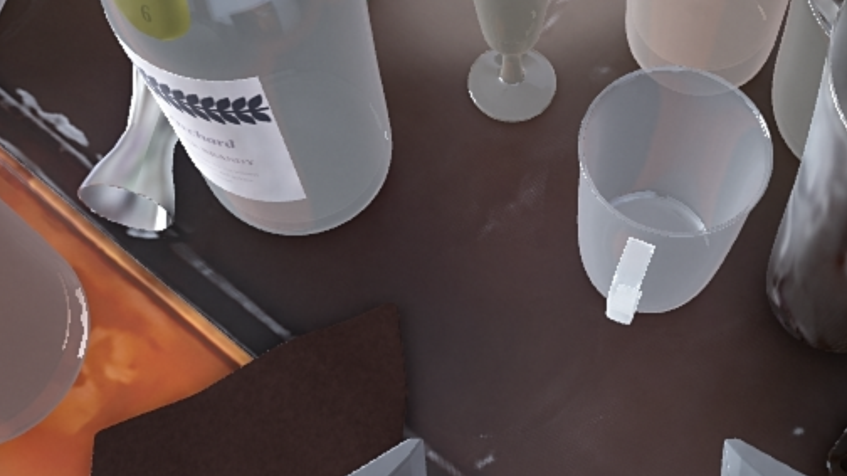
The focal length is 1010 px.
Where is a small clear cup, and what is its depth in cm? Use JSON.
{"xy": [654, 232], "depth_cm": 35.2}
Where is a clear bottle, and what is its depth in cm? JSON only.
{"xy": [273, 95], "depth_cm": 34.7}
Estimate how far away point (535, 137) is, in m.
0.470
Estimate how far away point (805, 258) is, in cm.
36.8
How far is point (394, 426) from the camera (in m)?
0.413
